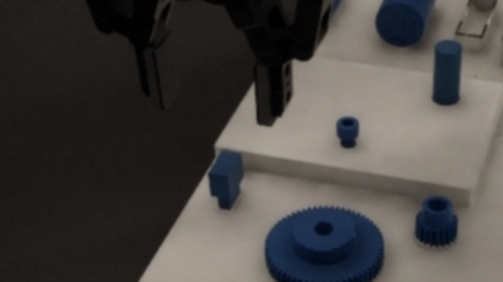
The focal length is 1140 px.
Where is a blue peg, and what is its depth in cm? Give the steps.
Pixel: (448, 81)
Endpoints: (445, 105), (449, 39)
Size in the image = √((449 − 445)² + (105 − 39)²) = 66 px
Actual size ≈ 3.9 cm
Distance from the camera = focal length × actual size ÷ size in the image = 1140 × 3.9 ÷ 66 = 67.4 cm
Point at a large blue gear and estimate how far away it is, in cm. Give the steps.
Pixel: (331, 235)
Endpoints: (265, 252), (384, 252)
Size in the image = 384 − 265 = 119 px
Actual size ≈ 6.2 cm
Distance from the camera = focal length × actual size ÷ size in the image = 1140 × 6.2 ÷ 119 = 59.4 cm
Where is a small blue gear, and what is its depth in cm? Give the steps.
Pixel: (442, 224)
Endpoints: (436, 196), (436, 246)
Size in the image = 246 − 196 = 50 px
Actual size ≈ 2.6 cm
Distance from the camera = focal length × actual size ÷ size in the image = 1140 × 2.6 ÷ 50 = 59.3 cm
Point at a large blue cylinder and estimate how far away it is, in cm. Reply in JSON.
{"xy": [399, 29], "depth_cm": 74.8}
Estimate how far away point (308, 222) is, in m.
0.595
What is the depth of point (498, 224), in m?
0.615
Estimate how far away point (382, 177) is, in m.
0.634
